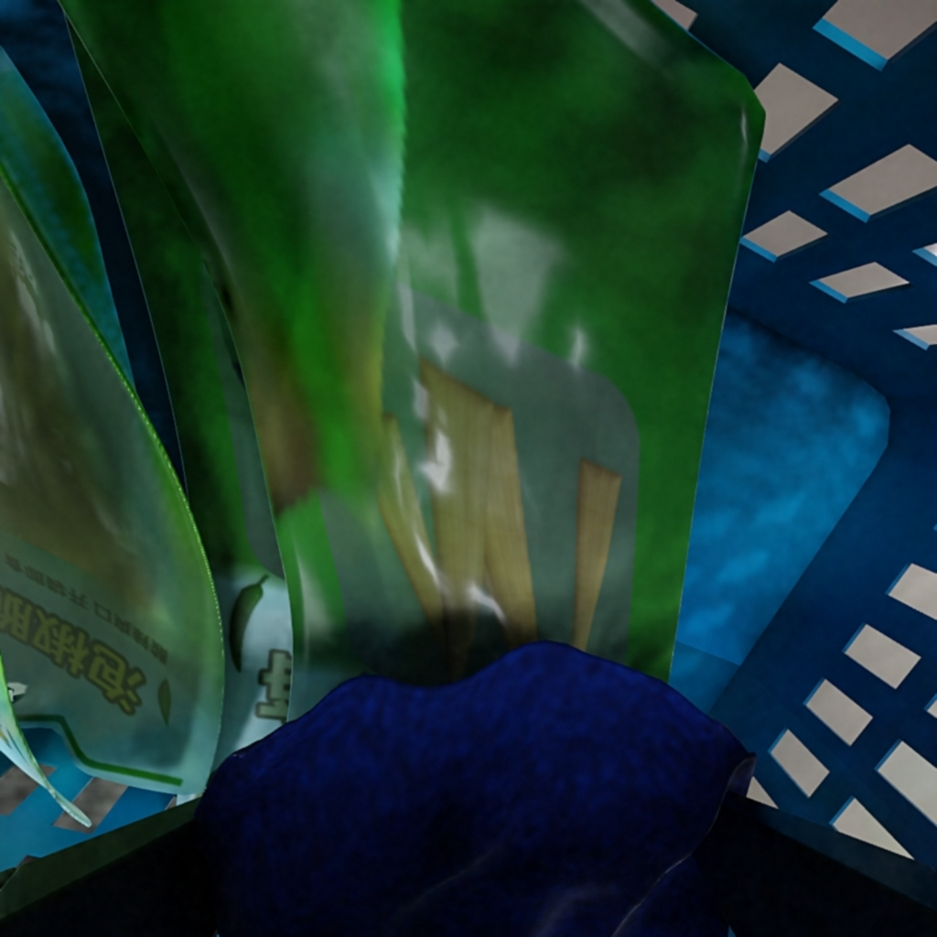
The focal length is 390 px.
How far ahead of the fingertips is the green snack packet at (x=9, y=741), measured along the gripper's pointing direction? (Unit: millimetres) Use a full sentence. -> In the gripper's forward direction, the gap from the tips to the green snack packet at (x=9, y=741) measures 22 millimetres.
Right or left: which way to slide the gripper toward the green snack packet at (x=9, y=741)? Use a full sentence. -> The green snack packet at (x=9, y=741) lies to the gripper's left.
